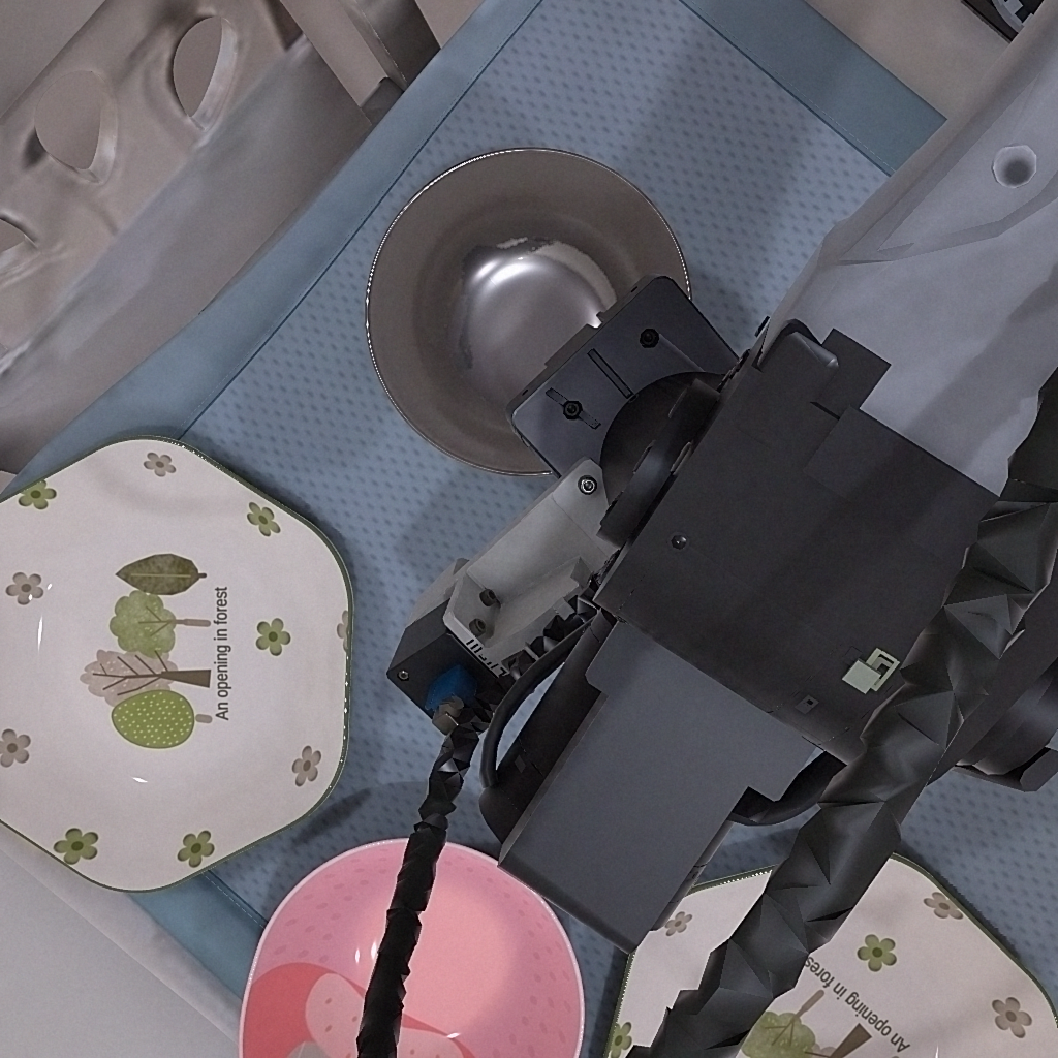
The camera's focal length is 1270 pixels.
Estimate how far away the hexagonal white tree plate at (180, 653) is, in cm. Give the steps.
True span: about 19.3 cm
Edges: (177, 440), (177, 885)
Apparent span = 885 - 440 = 445 px
Distance from the camera = focal length * true span / apparent span = 1270 * 19.3 / 445 = 55.1 cm
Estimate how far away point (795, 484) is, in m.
0.202
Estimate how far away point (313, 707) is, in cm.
55.6
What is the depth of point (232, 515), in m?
0.556
